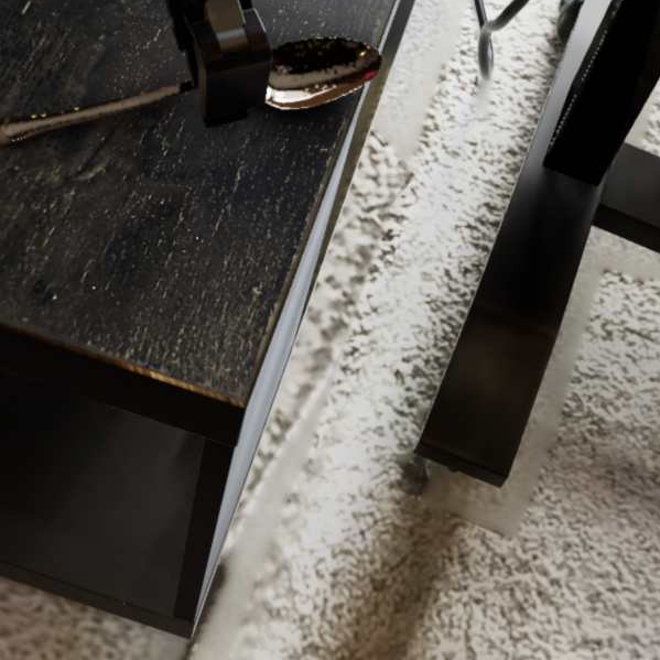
> Compute the depth of the spoon located at (320, 73) in camera coordinates.
23.4in
> How long would a straight line from the surface at (616, 501) to the spoon located at (320, 73) be?
19.9in
> I want to know how far the surface at (597, 490) is from the camera.
37.5in
> Taking 50in as the threshold, is the surface at (19, 238) beyond it from the camera? Reply YES or NO.
NO
> Between the surface at (616, 501) and the surface at (56, 315), what's closest to the camera?
the surface at (56, 315)
> What depth does the camera see the surface at (256, 450) at?
34.0in
> Estimate the camera's range to the surface at (580, 553).
36.4in
> The surface at (256, 450) is how far from the surface at (56, 315)?
14.7in
